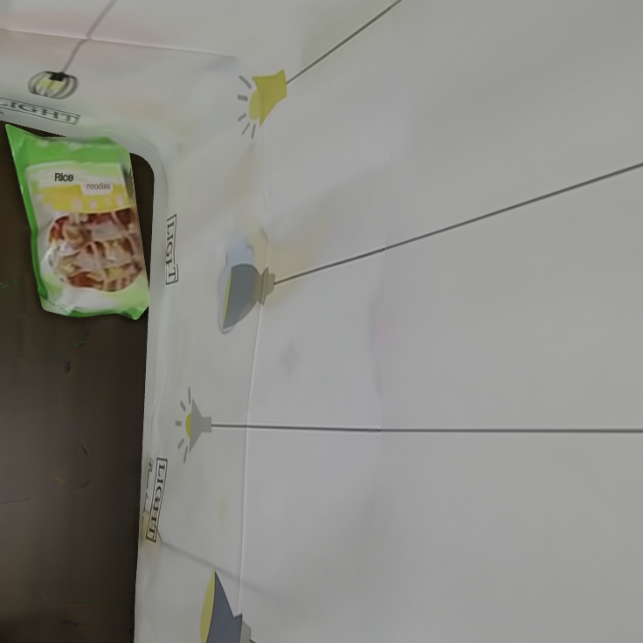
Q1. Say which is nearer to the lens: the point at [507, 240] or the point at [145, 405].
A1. Measured from the camera, the closer of the point at [507, 240] and the point at [145, 405] is the point at [507, 240].

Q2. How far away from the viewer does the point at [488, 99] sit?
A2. The camera is separated from the point at [488, 99] by 41.4 cm.

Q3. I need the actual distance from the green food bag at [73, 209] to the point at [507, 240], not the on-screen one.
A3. The actual distance between the green food bag at [73, 209] and the point at [507, 240] is close to 52.5 cm.

